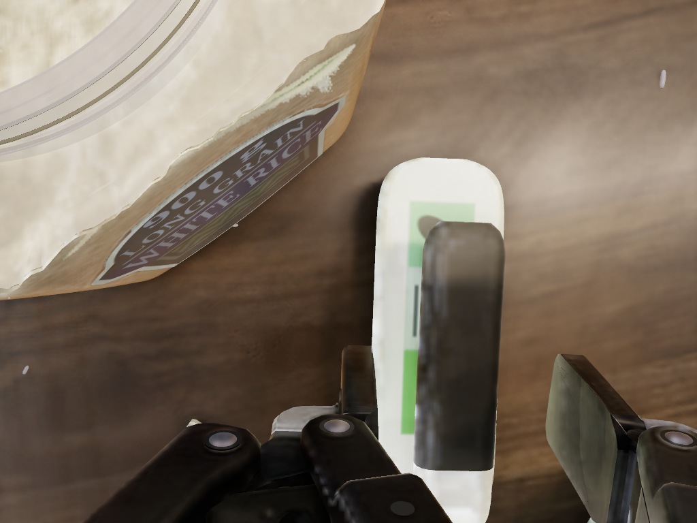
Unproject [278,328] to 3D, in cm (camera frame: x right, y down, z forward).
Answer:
(-2.3, 2.2, 23.2)

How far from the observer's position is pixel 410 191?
0.205 metres

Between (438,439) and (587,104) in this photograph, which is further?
(587,104)

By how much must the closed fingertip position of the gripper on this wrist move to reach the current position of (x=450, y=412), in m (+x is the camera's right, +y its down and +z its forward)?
(-0.002, 0.007, 0.002)

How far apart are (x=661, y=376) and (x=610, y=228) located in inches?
2.05

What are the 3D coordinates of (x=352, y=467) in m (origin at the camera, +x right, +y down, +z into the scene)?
(0.001, 0.031, 0.106)

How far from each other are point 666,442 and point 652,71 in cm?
15.9

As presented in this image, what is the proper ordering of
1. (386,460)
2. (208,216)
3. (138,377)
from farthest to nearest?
(138,377)
(208,216)
(386,460)

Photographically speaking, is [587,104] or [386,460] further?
[587,104]

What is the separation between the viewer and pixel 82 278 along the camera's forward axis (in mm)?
141

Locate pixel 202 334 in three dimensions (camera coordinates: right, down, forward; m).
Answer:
(-0.047, 0.024, 0.231)

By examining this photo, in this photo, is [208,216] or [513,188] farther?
[513,188]

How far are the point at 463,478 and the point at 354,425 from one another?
0.063 meters

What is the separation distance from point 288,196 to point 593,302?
106 mm

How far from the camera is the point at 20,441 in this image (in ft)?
0.748

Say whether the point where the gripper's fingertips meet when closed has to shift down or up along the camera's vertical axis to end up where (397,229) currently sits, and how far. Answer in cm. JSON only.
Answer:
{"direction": "up", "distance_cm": 3.8}

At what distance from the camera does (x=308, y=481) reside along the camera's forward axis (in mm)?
117

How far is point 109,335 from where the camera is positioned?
0.229 m

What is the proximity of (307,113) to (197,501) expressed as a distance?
0.077 metres

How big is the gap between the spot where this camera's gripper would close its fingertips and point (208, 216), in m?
0.071

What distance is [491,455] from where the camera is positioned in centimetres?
17.3

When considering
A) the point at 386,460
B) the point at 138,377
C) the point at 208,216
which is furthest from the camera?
the point at 138,377

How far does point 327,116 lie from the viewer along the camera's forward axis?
0.162 meters

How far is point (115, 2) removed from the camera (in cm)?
10.9

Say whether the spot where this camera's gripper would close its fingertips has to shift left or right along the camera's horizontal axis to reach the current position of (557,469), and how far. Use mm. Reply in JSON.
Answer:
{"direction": "right", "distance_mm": 43}

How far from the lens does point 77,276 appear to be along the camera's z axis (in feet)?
0.447

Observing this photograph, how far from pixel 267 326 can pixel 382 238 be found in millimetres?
53
